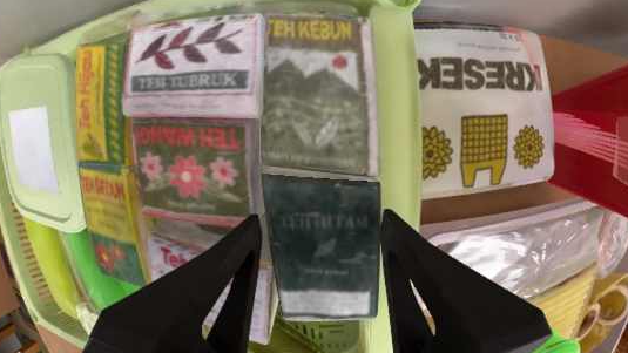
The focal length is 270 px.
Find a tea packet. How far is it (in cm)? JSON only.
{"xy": [312, 129], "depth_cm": 11.4}
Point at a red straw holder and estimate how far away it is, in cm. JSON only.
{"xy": [621, 93], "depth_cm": 9.6}
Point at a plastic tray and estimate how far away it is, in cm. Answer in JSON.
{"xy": [553, 209], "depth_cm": 14.9}
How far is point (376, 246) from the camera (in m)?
0.12
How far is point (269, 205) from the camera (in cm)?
11.7
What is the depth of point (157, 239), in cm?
11.8
